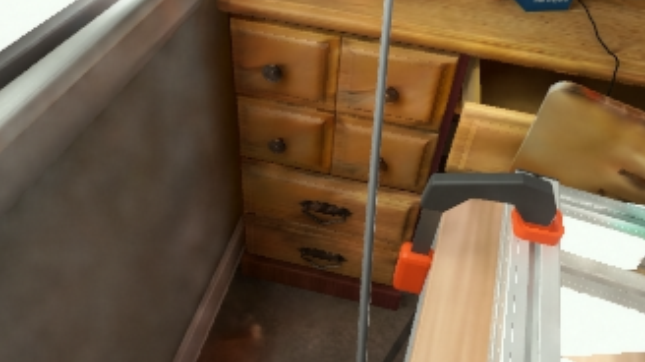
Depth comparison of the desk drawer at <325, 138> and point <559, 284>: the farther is the desk drawer at <325, 138>.
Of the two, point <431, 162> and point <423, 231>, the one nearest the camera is point <423, 231>.
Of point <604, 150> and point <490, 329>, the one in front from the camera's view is point <490, 329>.
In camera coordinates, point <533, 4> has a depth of 72.5cm.
